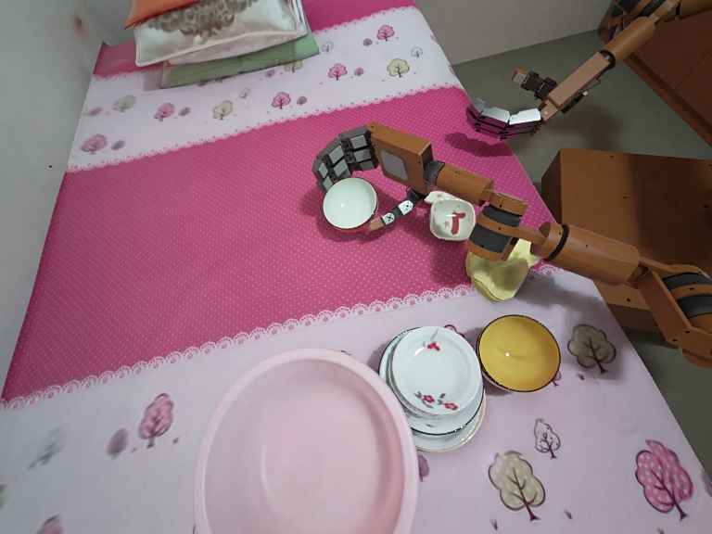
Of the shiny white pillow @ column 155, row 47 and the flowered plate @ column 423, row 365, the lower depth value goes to the flowered plate.
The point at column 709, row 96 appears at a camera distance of 132.4 centimetres.
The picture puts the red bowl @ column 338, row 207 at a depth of 74.7 centimetres.
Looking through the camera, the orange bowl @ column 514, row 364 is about 57.0 centimetres away.
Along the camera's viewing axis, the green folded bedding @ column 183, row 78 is 109.6 centimetres out.
